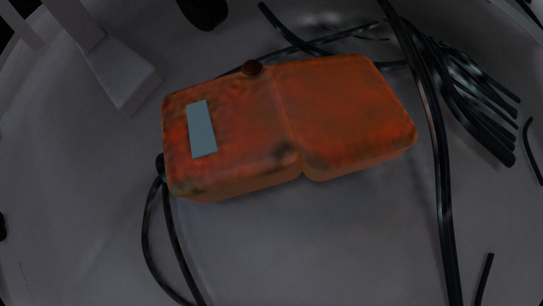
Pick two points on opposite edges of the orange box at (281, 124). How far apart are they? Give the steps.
Real size ~ 7.8 cm
Endpoints: (270, 66), (292, 179)
Apparent size = sqrt((292 - 270)**2 + (179 - 66)**2) = 115 px
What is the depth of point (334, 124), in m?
0.130
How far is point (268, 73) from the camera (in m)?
0.143
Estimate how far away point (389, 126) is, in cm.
13.2
